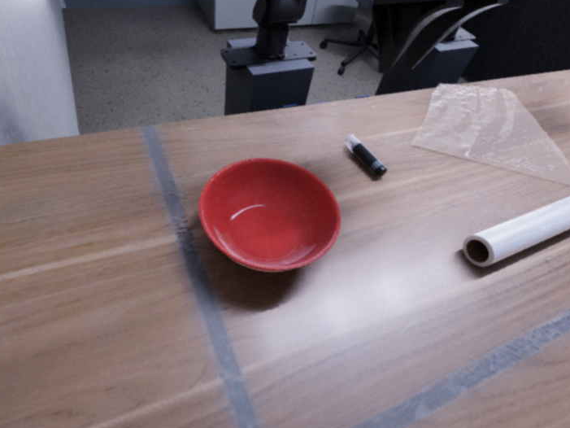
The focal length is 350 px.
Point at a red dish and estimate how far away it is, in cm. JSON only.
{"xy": [263, 223], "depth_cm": 44.0}
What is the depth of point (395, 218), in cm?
48.1
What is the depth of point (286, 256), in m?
0.41
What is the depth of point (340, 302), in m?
0.39
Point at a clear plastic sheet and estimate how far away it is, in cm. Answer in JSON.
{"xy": [492, 131], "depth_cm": 64.5}
